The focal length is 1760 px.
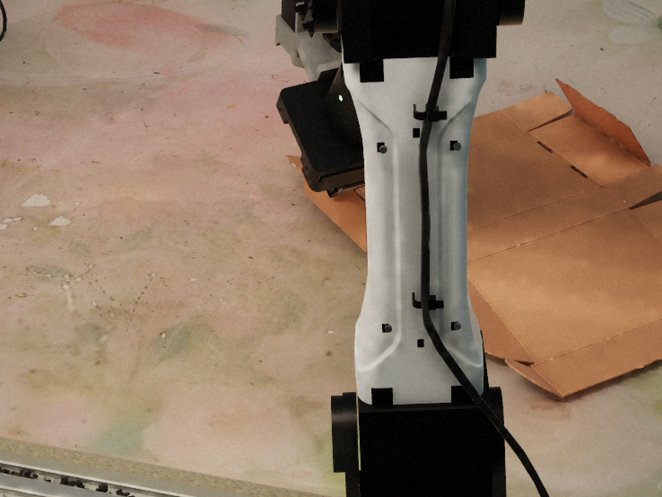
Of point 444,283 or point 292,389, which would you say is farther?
point 292,389

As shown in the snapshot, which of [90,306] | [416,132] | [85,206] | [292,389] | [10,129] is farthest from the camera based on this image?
[10,129]

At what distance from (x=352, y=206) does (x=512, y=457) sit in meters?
0.23

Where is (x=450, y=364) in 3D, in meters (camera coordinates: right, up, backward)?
(0.058, -0.056, -0.849)

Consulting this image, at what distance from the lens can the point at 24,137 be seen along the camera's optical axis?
138.3 centimetres

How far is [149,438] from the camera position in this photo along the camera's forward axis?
1.09 meters

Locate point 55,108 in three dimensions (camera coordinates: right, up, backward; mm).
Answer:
(-222, 113, -1418)

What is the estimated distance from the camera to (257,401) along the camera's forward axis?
111.6 cm

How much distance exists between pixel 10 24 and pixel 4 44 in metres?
0.04

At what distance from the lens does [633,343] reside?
114.1cm

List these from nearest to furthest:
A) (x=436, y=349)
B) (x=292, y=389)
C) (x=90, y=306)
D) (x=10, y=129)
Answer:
(x=436, y=349)
(x=292, y=389)
(x=90, y=306)
(x=10, y=129)

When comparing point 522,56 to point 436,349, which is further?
point 522,56

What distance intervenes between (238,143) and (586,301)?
1.081 feet

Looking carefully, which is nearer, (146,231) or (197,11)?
(146,231)

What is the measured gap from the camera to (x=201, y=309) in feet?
3.92

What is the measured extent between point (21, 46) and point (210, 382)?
1.604 ft

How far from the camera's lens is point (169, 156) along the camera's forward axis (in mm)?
1352

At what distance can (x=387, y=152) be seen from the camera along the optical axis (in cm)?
79.2

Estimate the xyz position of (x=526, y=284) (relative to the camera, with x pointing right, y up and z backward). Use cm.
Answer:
(13.1, -2.4, -118.2)

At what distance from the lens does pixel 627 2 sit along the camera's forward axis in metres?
1.52

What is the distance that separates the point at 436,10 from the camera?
2.454 feet

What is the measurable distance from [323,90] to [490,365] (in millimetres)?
210

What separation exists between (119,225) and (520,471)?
0.38m
